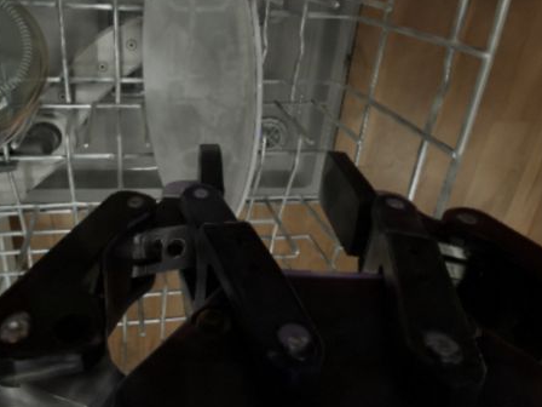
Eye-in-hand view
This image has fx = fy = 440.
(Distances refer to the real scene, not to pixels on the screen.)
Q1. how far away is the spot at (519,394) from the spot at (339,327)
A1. 1.2 inches

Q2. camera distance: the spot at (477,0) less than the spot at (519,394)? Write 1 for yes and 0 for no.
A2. 0

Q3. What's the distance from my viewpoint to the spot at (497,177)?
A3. 52.3 inches

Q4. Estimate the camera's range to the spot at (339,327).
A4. 3.6 inches

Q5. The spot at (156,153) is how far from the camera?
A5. 13.6 inches

